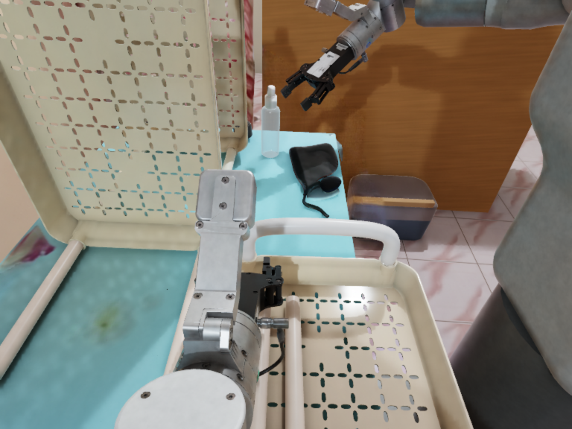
Compare the white frame rod at <299, 416> with the black pouch at <302, 161>: which one is closer to the camera? The white frame rod
How far back from the lens is the beige plastic shelf tray at <436, 376>? Approximately 38.8 centimetres
What distance separates the clear spray bottle at <274, 114> from the camera? Approximately 69.7 centimetres
which is nearer, the surface at <176, 93> or the surface at <225, 259> The surface at <225, 259>
What distance is the surface at <335, 5> from the camera at? Approximately 63.6 centimetres
